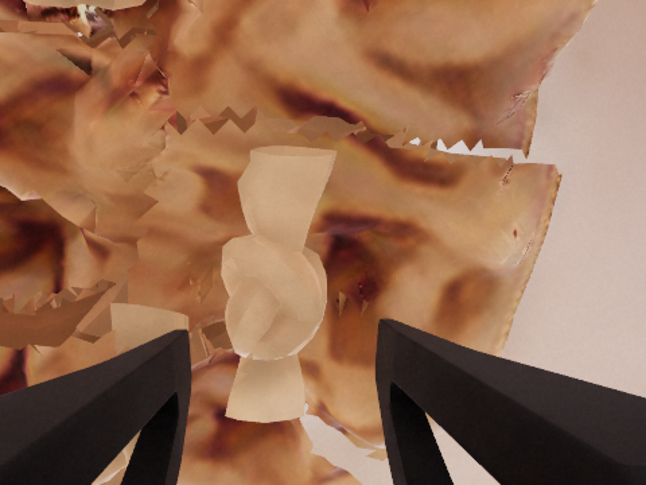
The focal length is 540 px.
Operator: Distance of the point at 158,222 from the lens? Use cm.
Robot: 11.8cm
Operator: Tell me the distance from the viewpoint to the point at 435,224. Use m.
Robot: 0.130m
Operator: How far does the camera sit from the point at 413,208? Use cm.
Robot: 12.9cm
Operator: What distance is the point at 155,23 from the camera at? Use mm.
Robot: 123mm
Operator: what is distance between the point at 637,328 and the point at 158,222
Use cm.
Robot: 10.2cm
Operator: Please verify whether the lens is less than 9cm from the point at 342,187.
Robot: No
